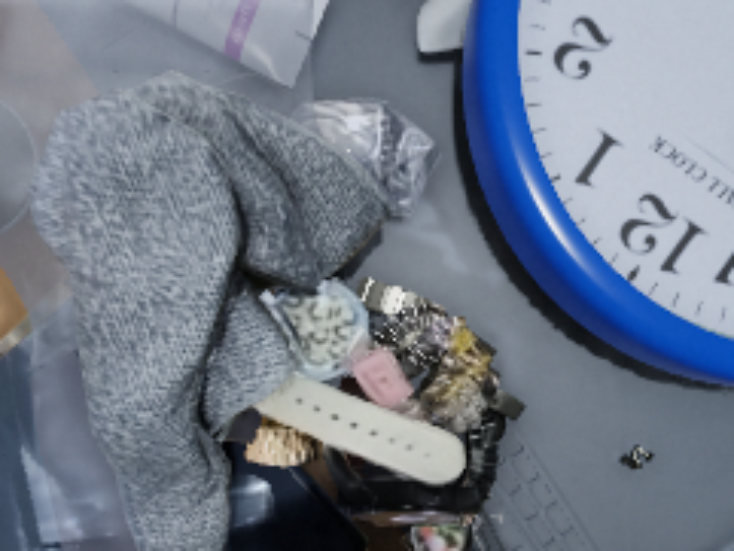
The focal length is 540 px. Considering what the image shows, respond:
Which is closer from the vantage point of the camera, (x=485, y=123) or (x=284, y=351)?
(x=284, y=351)

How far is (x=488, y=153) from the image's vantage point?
201 mm

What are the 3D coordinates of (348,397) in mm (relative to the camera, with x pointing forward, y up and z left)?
(198, -48, 6)

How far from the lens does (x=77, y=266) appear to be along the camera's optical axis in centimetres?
15.7

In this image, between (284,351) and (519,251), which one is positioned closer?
(284,351)

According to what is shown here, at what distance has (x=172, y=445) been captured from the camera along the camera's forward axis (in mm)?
154

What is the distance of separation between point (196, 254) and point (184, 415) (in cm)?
4.8

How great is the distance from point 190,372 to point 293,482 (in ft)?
0.234

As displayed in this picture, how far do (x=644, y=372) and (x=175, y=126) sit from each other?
0.209 m

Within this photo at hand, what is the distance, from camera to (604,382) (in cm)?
23.2

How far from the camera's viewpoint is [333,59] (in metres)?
0.253

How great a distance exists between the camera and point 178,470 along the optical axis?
6.44 inches

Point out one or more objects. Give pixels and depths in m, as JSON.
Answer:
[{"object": "dark wristwatch", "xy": [446, 506], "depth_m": 0.181}, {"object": "clear zip bag", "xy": [126, 7], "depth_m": 0.174}]

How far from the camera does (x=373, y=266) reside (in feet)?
0.792

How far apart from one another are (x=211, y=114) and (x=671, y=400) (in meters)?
0.217

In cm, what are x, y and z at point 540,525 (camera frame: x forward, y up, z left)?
(22.6, -11.5, -7.9)

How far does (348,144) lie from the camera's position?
21.7 centimetres
